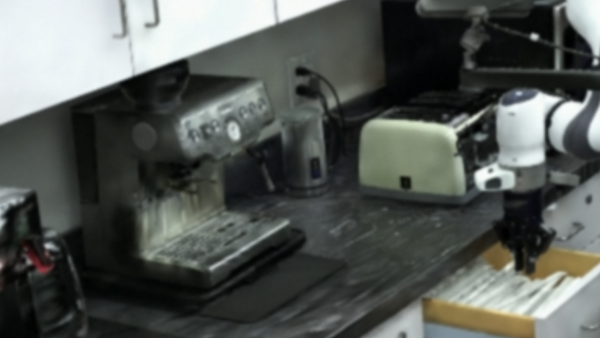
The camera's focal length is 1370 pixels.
Weighing the black mat seen at column 259, row 293 against the spot at pixel column 528, row 33 for camera distance, the nearer is the black mat seen at column 259, row 293.
From the lens, the spot at pixel column 519, row 39 is about 3.15m away.
The spot at pixel column 181, row 165 has a depth from the camera of 2.43m.
From the lens, the espresso machine seen at column 156, row 125 is about 2.42m away.
The spot at pixel column 379, row 236 and the spot at pixel column 181, row 165 sit about 0.51m from each other.
The camera sees the spot at pixel column 275, row 285 at a depth of 2.54m.
In camera coordinates, the spot at pixel column 379, row 236 has a depth of 2.76m.
